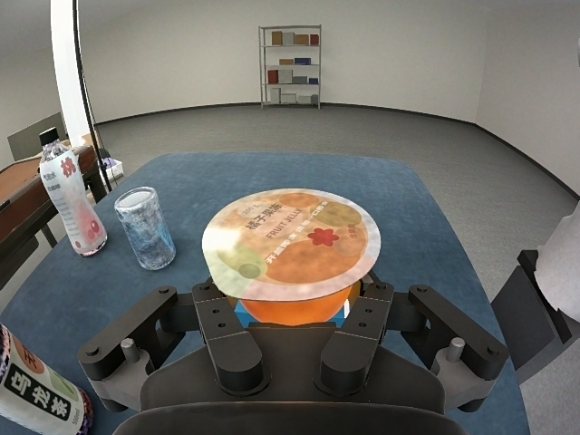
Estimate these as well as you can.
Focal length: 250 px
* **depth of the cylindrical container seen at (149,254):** 280 mm
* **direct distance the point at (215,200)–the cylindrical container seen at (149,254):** 183 mm
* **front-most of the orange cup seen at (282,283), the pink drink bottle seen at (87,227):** The orange cup
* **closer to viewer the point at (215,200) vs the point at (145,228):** The point at (145,228)
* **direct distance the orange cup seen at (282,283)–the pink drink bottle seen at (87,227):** 363 mm
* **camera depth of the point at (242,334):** 63 mm
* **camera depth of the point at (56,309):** 222 mm
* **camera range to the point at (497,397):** 140 mm
